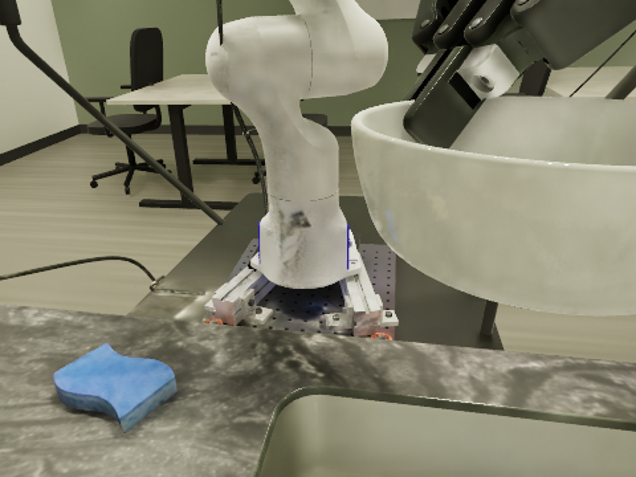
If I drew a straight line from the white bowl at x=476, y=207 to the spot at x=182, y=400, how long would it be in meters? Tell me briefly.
Approximately 0.439 m.
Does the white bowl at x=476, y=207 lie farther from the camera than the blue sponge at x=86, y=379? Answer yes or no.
No
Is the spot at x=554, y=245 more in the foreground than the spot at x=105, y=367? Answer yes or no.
Yes
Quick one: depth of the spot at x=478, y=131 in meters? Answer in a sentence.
I'd say 0.203 m.
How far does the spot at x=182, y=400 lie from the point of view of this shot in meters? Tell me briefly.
Somewhere near 0.479 m.
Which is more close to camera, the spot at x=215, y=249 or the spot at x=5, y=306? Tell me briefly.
The spot at x=5, y=306, it seems.
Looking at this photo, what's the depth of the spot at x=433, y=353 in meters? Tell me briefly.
About 0.542 m.
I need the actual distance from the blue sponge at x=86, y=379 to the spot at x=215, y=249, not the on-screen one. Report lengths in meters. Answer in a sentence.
That's roughly 0.578 m.
